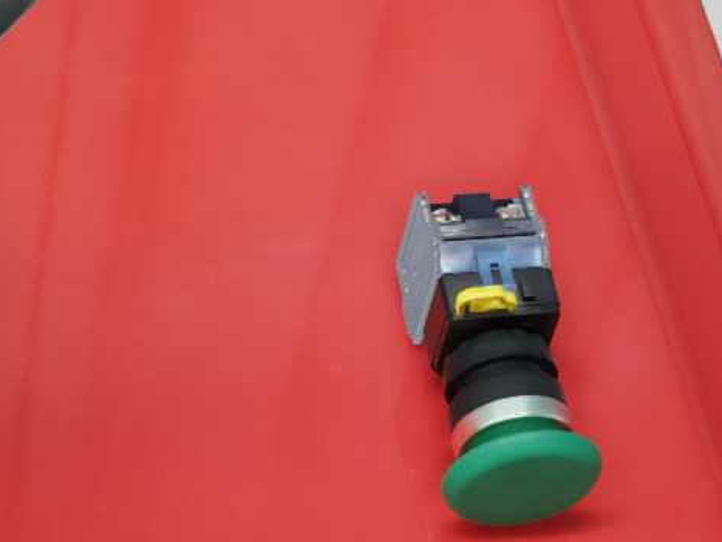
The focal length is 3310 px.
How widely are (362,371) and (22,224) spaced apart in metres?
0.090

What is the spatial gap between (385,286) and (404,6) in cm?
8.7

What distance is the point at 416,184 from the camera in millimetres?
821

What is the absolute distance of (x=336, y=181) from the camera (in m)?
0.818

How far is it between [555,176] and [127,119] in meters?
0.108

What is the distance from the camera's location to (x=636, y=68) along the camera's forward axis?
0.830 m

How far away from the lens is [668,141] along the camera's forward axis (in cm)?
81.5

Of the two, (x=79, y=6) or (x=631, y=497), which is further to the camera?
(x=79, y=6)

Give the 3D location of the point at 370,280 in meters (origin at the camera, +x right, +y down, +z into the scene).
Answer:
(0.002, 0.002, 0.803)

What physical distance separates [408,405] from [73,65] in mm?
124

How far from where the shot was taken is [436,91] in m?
0.838

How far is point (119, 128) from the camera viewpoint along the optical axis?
0.817 metres

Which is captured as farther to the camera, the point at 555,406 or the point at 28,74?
the point at 28,74

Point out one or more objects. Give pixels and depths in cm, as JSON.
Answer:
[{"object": "green button", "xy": [447, 271], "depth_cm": 76.8}]

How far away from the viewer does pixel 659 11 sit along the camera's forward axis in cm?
82.6

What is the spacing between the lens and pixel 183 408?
775mm

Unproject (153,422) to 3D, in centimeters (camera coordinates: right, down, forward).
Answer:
(-4.8, 3.5, 77.2)
